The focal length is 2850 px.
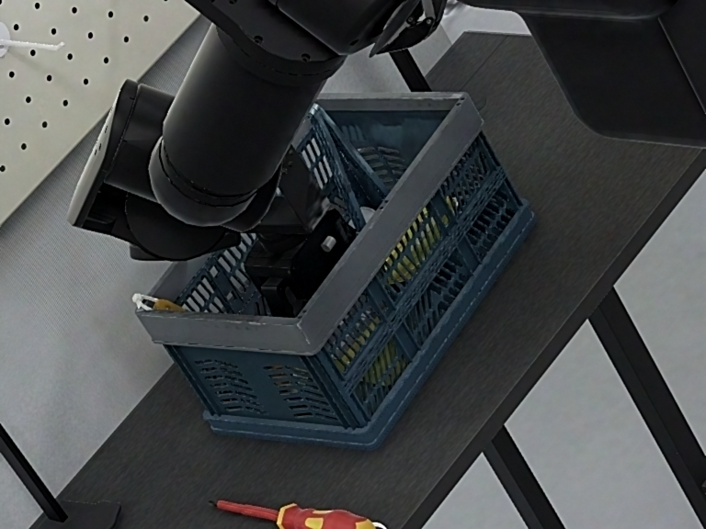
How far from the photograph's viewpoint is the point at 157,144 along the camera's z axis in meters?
1.998

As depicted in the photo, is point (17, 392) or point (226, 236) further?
point (17, 392)

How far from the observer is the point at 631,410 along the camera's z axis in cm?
372.3

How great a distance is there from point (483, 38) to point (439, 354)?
19.71 inches

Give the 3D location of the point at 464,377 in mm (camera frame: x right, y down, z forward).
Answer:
(96, 97, 2451)

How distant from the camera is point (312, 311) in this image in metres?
2.358

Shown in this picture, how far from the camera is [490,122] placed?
2745 mm

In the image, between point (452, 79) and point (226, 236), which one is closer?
point (226, 236)

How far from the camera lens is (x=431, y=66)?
2874 mm

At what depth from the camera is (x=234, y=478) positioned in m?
2.493

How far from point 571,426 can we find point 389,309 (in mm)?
1352

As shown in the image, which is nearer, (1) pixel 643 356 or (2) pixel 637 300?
(1) pixel 643 356

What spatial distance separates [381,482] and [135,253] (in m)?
0.292

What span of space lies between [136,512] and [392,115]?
0.424 metres

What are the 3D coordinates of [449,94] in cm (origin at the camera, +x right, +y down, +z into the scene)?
(8.6, -15.0, 251.2)

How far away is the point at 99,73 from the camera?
8.305ft

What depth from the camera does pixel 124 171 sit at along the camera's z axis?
202.1 cm
